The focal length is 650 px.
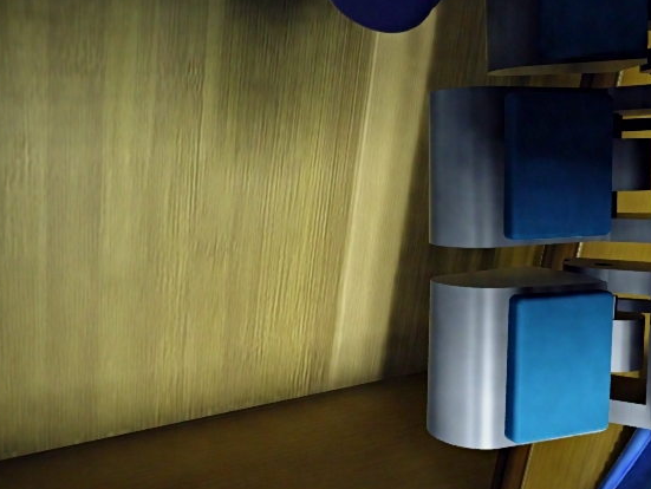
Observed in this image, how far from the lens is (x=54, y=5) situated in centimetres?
21.8

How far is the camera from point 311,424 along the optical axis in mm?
313

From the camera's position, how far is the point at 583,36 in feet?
0.383

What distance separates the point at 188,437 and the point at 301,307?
0.080 m

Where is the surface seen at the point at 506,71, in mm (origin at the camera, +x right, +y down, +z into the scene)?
(35, -34, 126)

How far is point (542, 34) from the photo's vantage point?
0.384 ft

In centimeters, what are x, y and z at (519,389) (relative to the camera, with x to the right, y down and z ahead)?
(2.8, 2.1, 9.7)

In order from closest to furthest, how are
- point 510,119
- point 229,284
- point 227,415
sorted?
point 510,119 < point 229,284 < point 227,415

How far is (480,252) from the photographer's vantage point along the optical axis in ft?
1.216

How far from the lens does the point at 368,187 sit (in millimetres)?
315

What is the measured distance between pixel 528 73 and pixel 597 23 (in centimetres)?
1.8

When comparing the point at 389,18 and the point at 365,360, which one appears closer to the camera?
the point at 389,18

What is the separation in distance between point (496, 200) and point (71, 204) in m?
0.190

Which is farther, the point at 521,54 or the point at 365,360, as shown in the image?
the point at 365,360

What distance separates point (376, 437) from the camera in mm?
310

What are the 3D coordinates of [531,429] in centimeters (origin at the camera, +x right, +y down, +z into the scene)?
(3.0, 2.7, 9.8)

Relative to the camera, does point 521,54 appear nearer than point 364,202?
Yes

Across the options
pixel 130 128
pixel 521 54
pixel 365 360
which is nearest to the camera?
pixel 521 54

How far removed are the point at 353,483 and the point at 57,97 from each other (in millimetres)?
195

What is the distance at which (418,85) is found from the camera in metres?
0.311

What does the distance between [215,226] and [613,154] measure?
192 mm

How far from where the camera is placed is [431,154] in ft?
0.340

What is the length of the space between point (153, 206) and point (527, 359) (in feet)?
0.638
